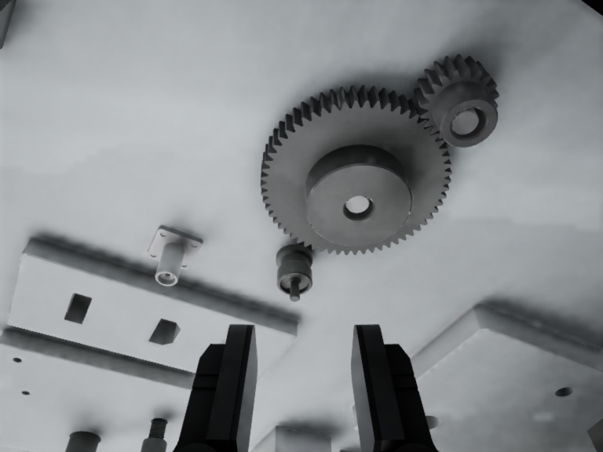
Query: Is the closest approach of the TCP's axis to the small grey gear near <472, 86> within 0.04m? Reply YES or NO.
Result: NO
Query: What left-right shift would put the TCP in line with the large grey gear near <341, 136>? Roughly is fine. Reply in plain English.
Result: Something like 0.01m right.
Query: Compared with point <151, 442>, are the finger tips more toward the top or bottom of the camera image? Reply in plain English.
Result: The finger tips are closer to the top edge than point <151, 442>.
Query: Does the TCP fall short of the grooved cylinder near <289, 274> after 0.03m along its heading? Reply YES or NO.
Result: YES
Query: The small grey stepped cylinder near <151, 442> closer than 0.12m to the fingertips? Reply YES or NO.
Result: NO
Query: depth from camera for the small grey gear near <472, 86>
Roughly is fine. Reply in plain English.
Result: 0.13m.
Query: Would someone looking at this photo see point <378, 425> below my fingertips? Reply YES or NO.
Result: YES.
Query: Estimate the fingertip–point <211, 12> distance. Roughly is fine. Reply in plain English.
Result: Estimated at 0.10m.
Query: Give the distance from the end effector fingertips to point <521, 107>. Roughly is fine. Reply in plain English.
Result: 0.10m in a straight line.
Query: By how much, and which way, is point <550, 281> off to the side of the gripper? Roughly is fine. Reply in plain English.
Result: Around 0.11m right.
